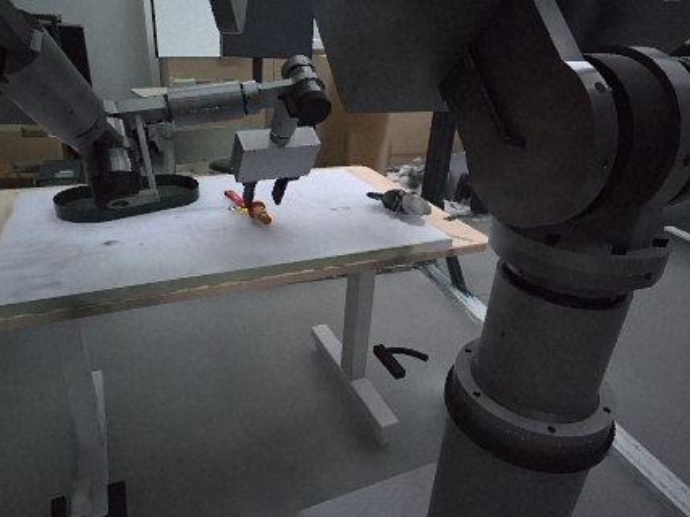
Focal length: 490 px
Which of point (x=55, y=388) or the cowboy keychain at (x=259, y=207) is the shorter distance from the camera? The cowboy keychain at (x=259, y=207)
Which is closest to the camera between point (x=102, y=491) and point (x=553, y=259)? Point (x=553, y=259)
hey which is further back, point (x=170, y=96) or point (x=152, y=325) Point (x=152, y=325)
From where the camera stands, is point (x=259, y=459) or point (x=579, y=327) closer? Point (x=579, y=327)
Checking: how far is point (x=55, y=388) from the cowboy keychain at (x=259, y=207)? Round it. Approximately 93cm
